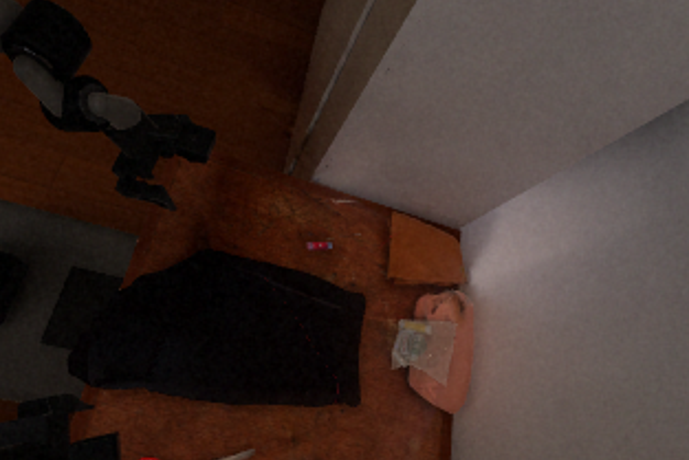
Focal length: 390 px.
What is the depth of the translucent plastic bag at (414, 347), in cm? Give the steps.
True size ≈ 10.3 cm
Edges: (394, 344), (451, 354)
Size in the image = √((451 − 394)² + (354 − 344)²) = 58 px
Distance from the camera = focal length × true size ÷ size in the image = 390 × 10.3 ÷ 58 = 69.3 cm
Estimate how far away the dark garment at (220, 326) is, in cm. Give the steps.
True size ≈ 46.6 cm
Edges: (94, 311), (358, 344)
Size in the image = √((358 − 94)² + (344 − 311)²) = 266 px
Distance from the camera = focal length × true size ÷ size in the image = 390 × 46.6 ÷ 266 = 68.3 cm
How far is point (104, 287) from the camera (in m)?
0.994
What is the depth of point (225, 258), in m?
0.713
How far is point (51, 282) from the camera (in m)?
0.971
